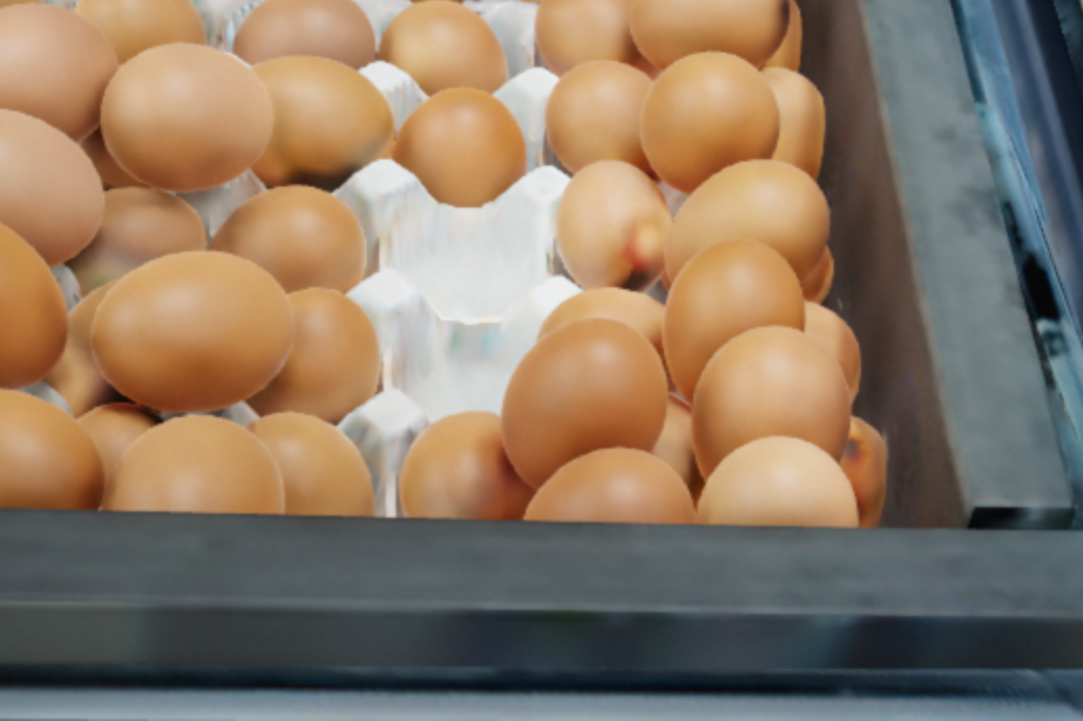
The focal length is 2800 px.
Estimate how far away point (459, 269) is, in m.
0.874
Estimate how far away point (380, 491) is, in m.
0.779
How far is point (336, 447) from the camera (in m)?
0.753
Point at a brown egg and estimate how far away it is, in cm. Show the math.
Position in the image: (139, 340)
Edges: (90, 332), (292, 332)
Apparent size = 292 − 90 = 202 px
True size ≈ 5.4 cm
Depth = focal length × true size / apparent size = 2800 × 5.4 / 202 = 74.9 cm
